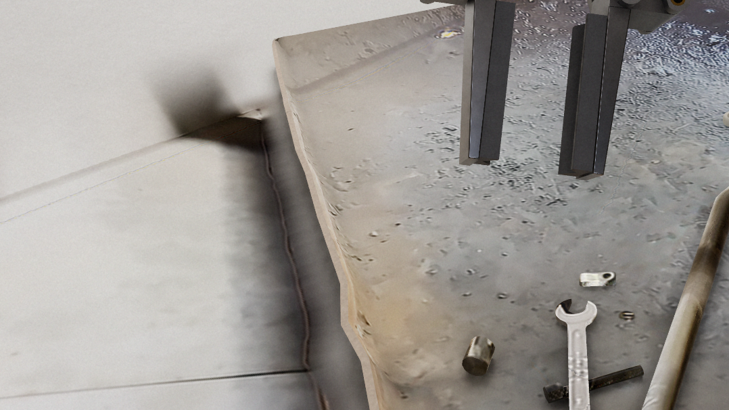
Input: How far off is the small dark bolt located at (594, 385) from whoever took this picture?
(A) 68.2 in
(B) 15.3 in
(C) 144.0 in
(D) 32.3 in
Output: B
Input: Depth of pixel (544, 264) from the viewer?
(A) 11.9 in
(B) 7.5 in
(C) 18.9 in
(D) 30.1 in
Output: C
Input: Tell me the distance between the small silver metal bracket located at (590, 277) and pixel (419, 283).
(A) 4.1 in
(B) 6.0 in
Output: A
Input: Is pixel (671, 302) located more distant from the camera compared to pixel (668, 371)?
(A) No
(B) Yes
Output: B
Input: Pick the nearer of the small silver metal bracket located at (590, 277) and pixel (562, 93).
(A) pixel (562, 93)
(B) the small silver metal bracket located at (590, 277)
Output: B
